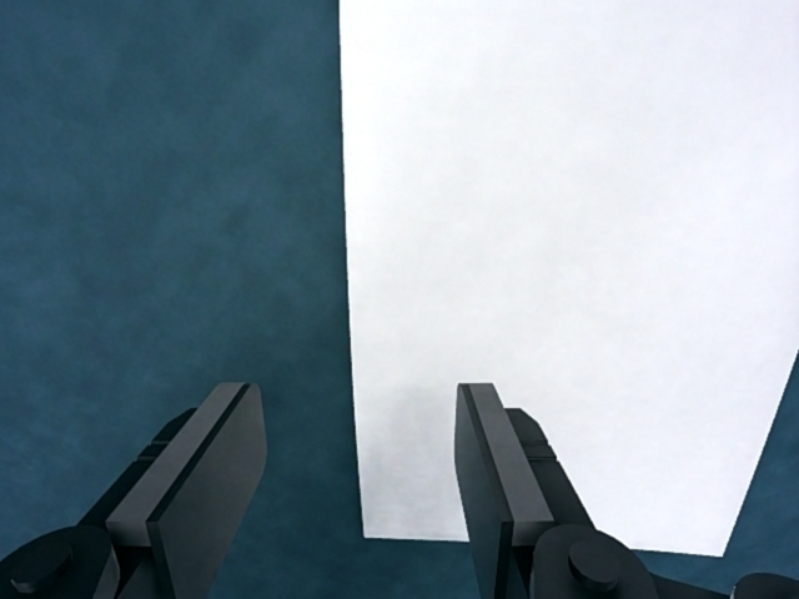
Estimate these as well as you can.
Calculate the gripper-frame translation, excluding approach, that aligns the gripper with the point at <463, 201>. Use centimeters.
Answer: right: 2.7 centimetres, then up: 4.2 centimetres
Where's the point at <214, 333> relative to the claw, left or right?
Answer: left
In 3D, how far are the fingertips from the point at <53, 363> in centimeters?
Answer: 12.3 centimetres
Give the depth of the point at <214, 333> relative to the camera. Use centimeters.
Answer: 14.0 centimetres
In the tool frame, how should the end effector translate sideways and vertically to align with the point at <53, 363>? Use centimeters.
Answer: left: 10.9 centimetres, then down: 1.3 centimetres
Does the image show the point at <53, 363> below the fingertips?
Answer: no
